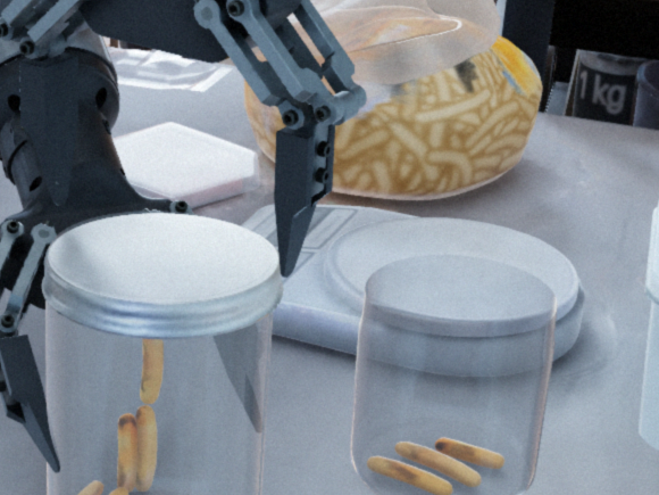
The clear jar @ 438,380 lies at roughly 24 inches from the camera.
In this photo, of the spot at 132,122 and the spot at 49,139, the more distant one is the spot at 132,122.
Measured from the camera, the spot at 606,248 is 37 inches away.
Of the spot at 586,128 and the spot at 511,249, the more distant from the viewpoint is the spot at 586,128.
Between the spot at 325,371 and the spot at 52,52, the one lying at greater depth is the spot at 325,371.
